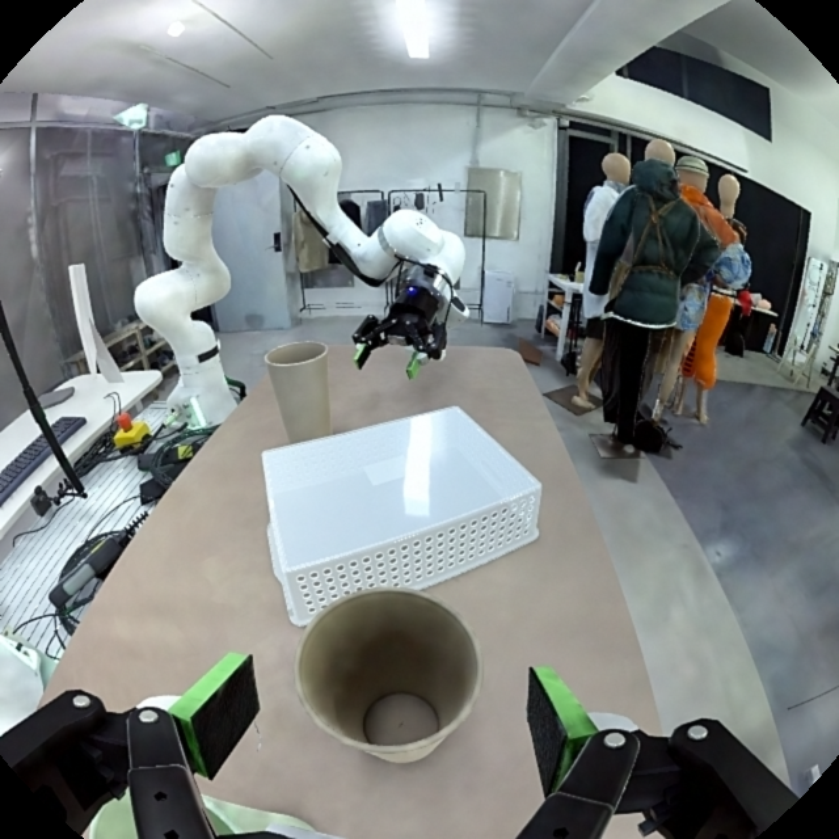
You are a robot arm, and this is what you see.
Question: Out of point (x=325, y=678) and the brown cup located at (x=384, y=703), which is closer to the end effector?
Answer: point (x=325, y=678)

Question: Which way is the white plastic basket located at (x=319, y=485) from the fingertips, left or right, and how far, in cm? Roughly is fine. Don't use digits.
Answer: nine centimetres left

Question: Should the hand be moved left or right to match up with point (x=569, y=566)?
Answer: right

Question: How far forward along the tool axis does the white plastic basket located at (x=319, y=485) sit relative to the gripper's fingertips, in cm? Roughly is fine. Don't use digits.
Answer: twenty-six centimetres

